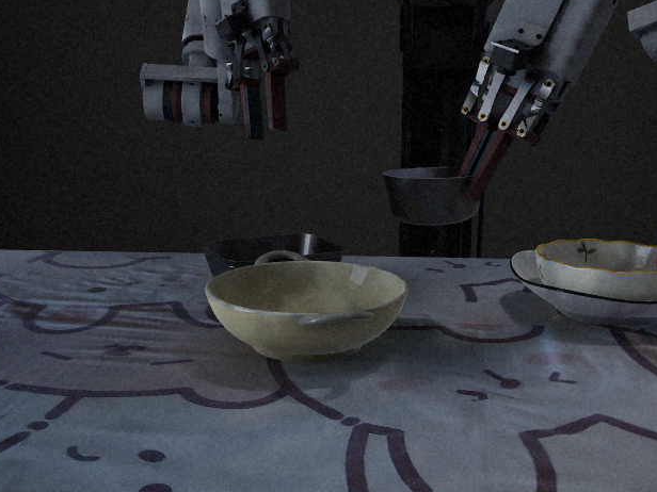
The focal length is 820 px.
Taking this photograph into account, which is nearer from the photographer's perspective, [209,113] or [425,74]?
[209,113]

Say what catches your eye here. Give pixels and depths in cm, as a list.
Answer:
- grey oval bowl [427, 206]: 71.9 cm
- cream bowl [317, 310]: 76.9 cm

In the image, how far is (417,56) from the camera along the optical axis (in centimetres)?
147.1

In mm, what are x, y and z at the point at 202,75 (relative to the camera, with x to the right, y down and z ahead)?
(-181, -245, 1174)

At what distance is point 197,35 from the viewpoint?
1.23 meters

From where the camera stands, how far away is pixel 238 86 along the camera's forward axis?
0.95m

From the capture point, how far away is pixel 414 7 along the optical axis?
1.45m

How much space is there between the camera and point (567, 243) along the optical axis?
0.88 m

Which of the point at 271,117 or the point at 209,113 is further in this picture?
the point at 209,113

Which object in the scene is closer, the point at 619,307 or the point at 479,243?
the point at 619,307

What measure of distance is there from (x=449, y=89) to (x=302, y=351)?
0.99 meters

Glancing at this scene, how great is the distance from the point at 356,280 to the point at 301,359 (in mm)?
129

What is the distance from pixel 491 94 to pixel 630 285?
21.8 centimetres

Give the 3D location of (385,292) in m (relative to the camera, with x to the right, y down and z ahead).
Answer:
(0.052, 0.042, 0.748)

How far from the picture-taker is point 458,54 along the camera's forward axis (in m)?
1.46

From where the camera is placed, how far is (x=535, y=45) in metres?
0.69

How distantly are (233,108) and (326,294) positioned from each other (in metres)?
0.50

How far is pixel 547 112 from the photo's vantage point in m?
0.72
